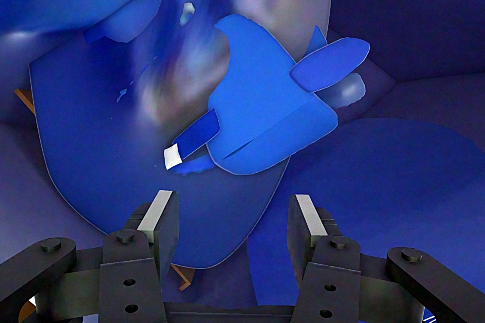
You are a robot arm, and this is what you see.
[request] What move in the plane at right angles to the fingers makes the tool tip face pixel (292, 300) head-on (metres)? Number only. Count right and down as positive.
[reply] [+0.055, +0.185]
[request] what's the forward distance to pixel (292, 300) from the fingertips along the gripper's pointing direction
I need it in metres. Number only.
[reply] 0.207
[request] Please state the horizontal and vertical adjustment that aligns the gripper's axis with pixel (443, 263). I need it in metres. Number only. Use signs: + is right and down.
[reply] [+0.172, +0.114]
[request] vertical distance from gripper axis to pixel (264, 30) (tool frame) (metres)? Number only. Use signs: + is down.
[reply] -0.075
[request] Looking down from my wrist, is pixel (264, 30) off to my left?
[reply] No.
